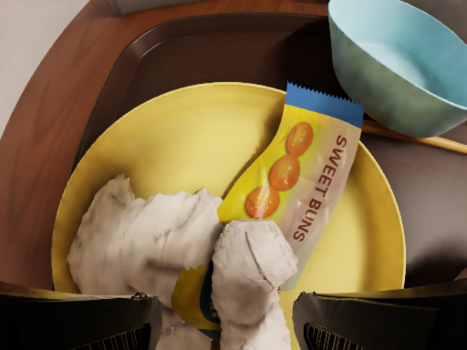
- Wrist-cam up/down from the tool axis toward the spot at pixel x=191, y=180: up
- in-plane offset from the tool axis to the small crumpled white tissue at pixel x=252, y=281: right: 0.3 inches / up: 0.2 inches
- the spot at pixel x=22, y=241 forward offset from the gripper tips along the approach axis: 2.6 inches
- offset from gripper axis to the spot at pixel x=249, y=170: right: 0.3 inches / up: 2.1 inches
